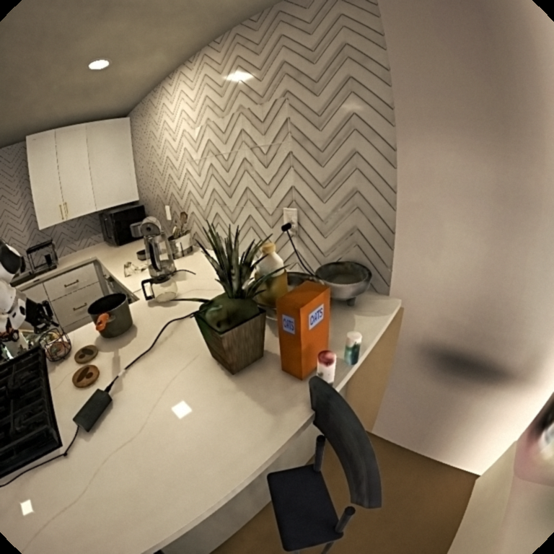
From where the picture was taken, the cast iron grate near (45, 415) is about 16.6 inches away.
From where the picture was taken, the dark saucepan near (105, 309) is about 34.9 inches away.
From where the picture was taken, the footed bowl near (342, 285) is about 33.5 inches away.
From where the picture was taken, the dark chair near (299, 519) is about 17.5 inches away.
From where the picture was taken, point (354, 335) is about 24.3 inches away.
